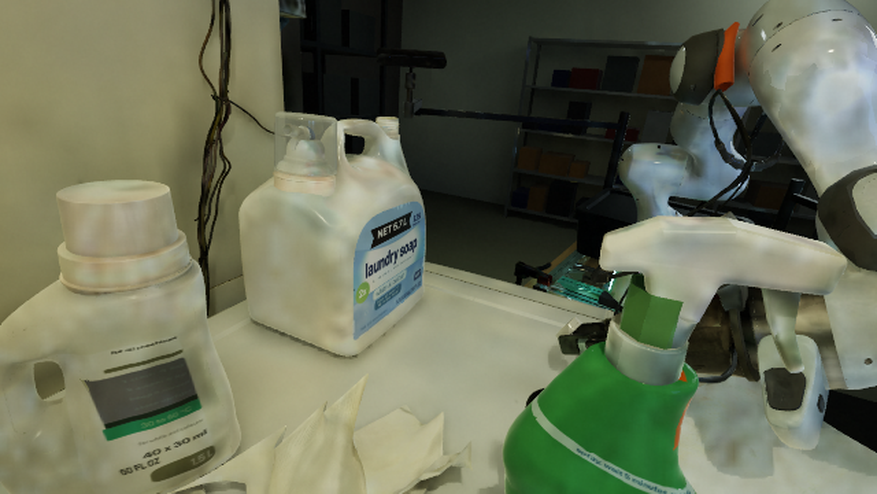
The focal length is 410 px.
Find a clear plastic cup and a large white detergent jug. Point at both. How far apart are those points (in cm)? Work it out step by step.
Clear plastic cup: pixel (292, 155), depth ≈ 41.0 cm
Large white detergent jug: pixel (335, 272), depth ≈ 42.7 cm
Gap in the image plane ≈ 12.3 cm
Depth gap = 42.7 - 41.0 = 1.7 cm
Straight-line distance = √(gap in the image plane² + depth gap²) = √(12.3² + 1.7²) = 12.4 cm
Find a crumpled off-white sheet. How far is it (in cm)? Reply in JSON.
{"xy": [322, 439], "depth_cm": 25.7}
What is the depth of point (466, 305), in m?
0.62
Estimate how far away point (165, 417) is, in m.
0.29
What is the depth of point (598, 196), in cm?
142.9
